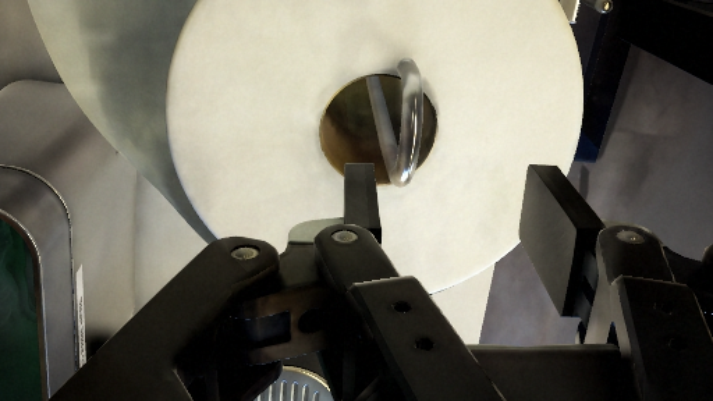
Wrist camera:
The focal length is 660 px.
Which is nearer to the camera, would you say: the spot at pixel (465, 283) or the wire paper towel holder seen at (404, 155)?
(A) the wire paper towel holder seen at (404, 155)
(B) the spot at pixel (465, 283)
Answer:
A
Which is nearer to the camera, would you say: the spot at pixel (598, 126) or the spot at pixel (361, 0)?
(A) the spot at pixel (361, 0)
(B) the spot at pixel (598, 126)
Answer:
A
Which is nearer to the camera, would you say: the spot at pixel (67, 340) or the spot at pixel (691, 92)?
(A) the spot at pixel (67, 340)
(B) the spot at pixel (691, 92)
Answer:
A
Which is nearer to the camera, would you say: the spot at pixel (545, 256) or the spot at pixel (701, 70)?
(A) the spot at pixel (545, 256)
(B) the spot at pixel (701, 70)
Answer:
A
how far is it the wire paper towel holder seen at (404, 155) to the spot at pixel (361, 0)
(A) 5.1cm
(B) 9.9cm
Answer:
A
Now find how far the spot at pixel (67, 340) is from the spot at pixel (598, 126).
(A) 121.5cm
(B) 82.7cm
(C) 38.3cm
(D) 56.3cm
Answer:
A
